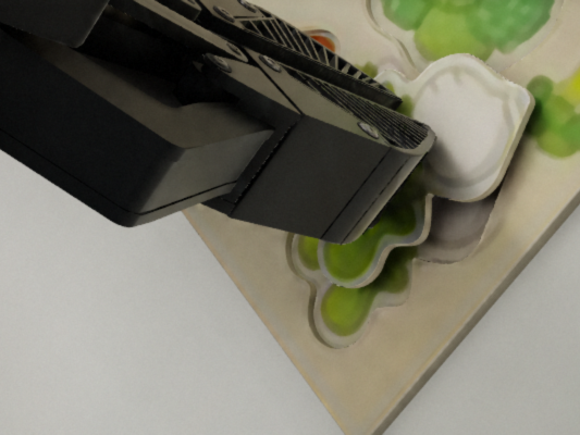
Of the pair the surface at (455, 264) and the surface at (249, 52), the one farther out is the surface at (455, 264).
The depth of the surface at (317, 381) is 263 mm.
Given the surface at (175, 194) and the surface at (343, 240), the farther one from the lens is the surface at (343, 240).
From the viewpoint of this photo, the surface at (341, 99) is 207 mm away.
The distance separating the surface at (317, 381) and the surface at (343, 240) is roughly 65 mm.
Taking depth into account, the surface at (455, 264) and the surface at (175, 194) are 108 mm apart.
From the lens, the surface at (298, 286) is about 273 mm away.
